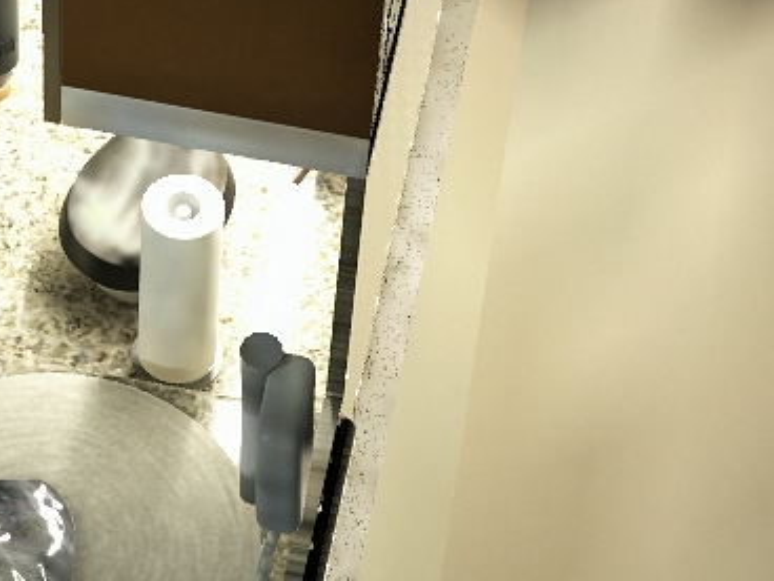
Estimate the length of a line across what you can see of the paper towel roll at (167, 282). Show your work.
Real span ≈ 9.1 cm
Endpoints: (139, 282), (220, 283)
Span in the image = √((220 − 139)² + (283 − 282)²) = 81 px
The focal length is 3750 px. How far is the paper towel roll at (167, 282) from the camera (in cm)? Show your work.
Depth = focal length × real span / span in the image = 3750 × 9.1 / 81 = 421.3 cm
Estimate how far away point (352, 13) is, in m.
3.535
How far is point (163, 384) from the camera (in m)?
4.279
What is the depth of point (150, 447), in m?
4.094
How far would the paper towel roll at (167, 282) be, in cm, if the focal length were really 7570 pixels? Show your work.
Depth = focal length × real span / span in the image = 7570 × 9.1 / 81 = 850.5 cm
